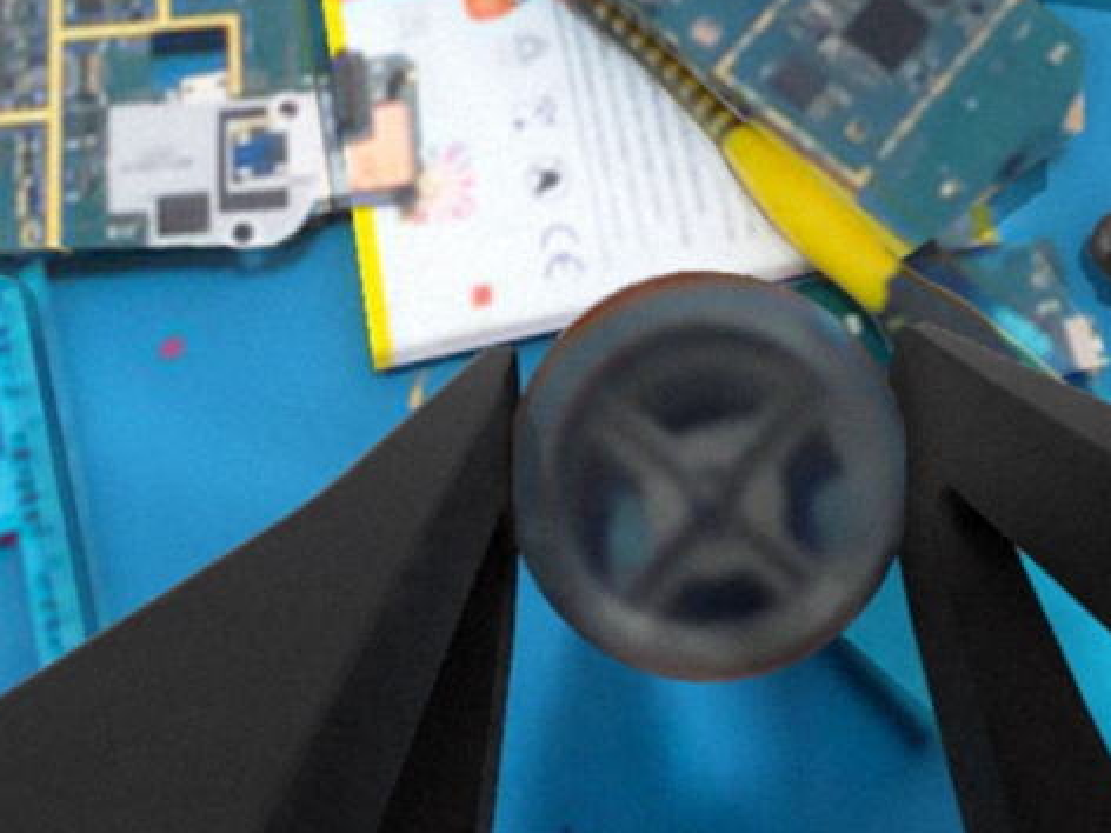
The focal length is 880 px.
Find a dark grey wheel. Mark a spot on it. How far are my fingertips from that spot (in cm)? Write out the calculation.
Where the fingertips would meet: at (701, 394), depth ≈ 8.3 cm
Dark grey wheel: at (686, 530), depth ≈ 7.6 cm
Ahead = object depth - fingertip depth = 7.6 - 8.3 = -0.7 cm
Right of the fingertips ≈ -0.2 cm
Down from the fingertips ≈ 1.1 cm
Distance = √(ahead² + right² + down²) = √((-0.7)² + (-0.2)² + 1.1²) = 1.3 cm
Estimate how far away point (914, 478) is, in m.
0.074
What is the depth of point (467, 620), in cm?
6.9
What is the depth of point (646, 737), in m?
0.126
